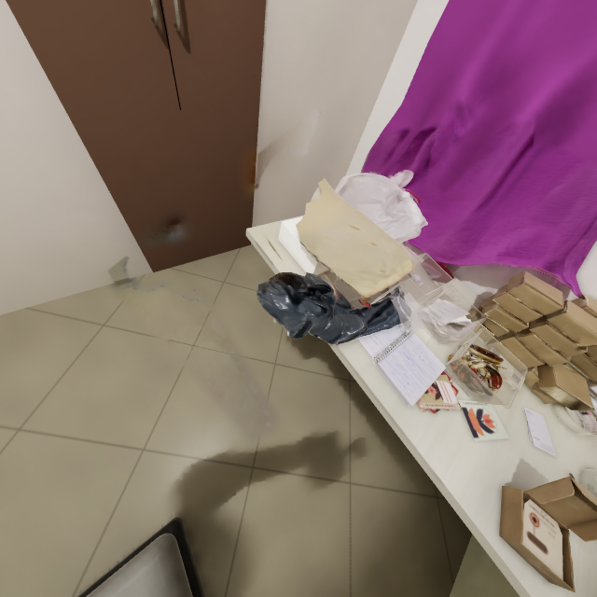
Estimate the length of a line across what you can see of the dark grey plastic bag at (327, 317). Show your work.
Real span ≈ 12.7 cm
Opposite edges: (325, 341), (332, 284)
Span in pixels = √((332 − 325)² + (341 − 284)²) = 57 px
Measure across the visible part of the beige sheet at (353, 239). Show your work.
Real span ≈ 13.1 cm
Opposite edges: (326, 266), (372, 221)
Span in pixels = √((372 − 326)² + (266 − 221)²) = 64 px
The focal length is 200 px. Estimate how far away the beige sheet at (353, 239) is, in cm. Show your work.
Depth = focal length × real span ÷ span in pixels = 200 × 13.1 ÷ 64 = 40.9 cm
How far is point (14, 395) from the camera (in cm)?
80.3
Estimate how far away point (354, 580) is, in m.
0.752
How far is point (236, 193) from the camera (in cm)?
115.8
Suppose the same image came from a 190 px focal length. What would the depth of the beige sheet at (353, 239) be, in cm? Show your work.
Depth = focal length × real span ÷ span in pixels = 190 × 13.1 ÷ 64 = 38.9 cm
